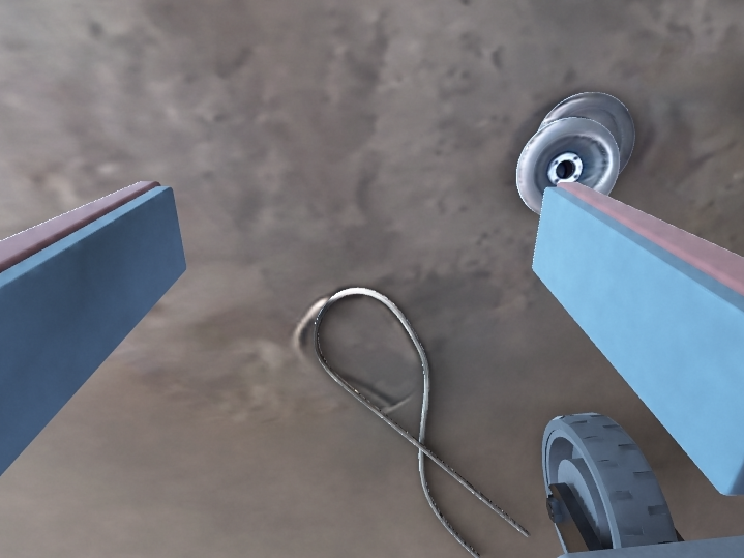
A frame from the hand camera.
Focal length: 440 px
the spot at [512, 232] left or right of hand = right
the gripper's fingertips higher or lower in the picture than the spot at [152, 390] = higher
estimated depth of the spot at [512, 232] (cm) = 41.5
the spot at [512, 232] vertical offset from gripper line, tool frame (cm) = down: 10.8
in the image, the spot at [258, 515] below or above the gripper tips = below
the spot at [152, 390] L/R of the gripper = left
